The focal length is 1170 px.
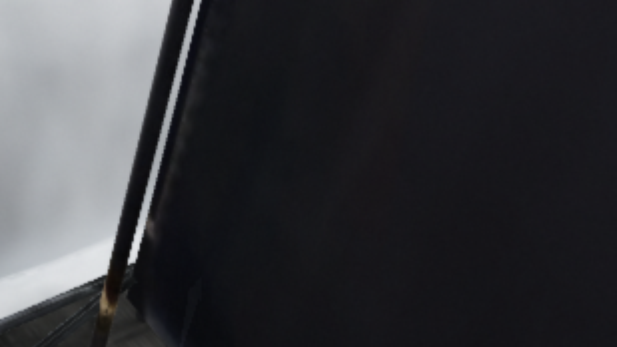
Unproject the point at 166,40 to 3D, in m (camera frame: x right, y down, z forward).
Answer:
(-0.179, -0.168, 1.468)

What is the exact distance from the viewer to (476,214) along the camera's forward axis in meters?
1.19

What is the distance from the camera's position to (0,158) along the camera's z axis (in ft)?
5.49

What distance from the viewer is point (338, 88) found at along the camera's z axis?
134.5 cm

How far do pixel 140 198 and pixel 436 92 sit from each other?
59.0 centimetres

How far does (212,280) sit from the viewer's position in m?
1.66

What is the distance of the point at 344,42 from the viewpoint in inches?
51.74

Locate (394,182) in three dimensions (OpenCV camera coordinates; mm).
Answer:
(94, 9, 1287)

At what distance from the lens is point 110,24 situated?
1654mm

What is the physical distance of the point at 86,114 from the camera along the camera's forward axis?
1.75 m

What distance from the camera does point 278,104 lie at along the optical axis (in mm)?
1451

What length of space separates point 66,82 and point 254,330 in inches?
17.39

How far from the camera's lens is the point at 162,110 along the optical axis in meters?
1.54

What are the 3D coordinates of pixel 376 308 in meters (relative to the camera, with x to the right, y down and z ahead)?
(0.078, 0.155, 1.367)
